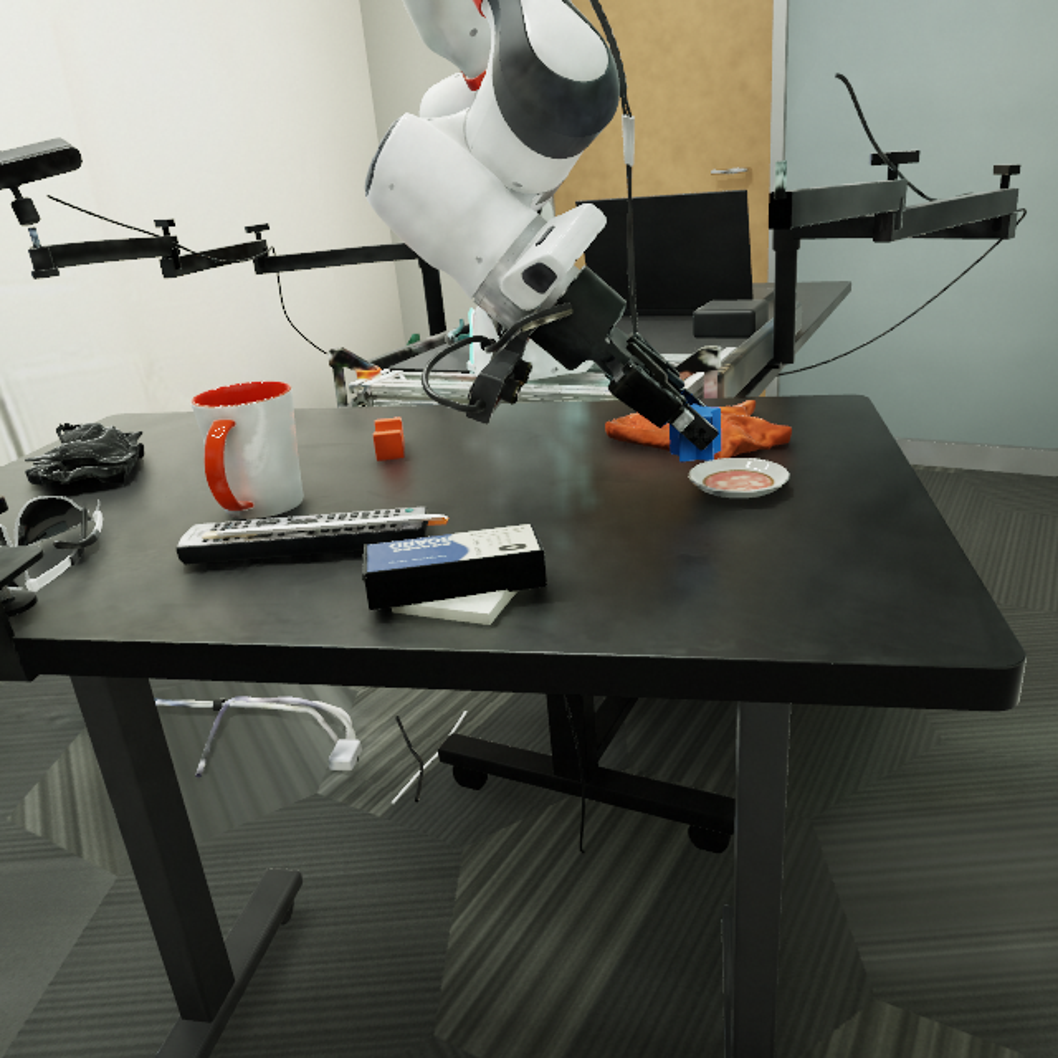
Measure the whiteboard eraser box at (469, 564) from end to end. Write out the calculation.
Actual span ≈ 12.8 cm
Edge pixels: (362, 578), (545, 555)
Span in pixels = √((545 − 362)² + (578 − 555)²) = 184 px
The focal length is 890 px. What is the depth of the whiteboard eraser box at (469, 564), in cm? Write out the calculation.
Depth = focal length × actual span / span in pixels = 890 × 12.8 / 184 = 61.9 cm
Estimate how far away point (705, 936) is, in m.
1.38
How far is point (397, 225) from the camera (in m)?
0.71
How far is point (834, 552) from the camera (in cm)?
67.0
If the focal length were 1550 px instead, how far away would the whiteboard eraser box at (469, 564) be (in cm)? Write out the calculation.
Depth = focal length × actual span / span in pixels = 1550 × 12.8 / 184 = 107.8 cm
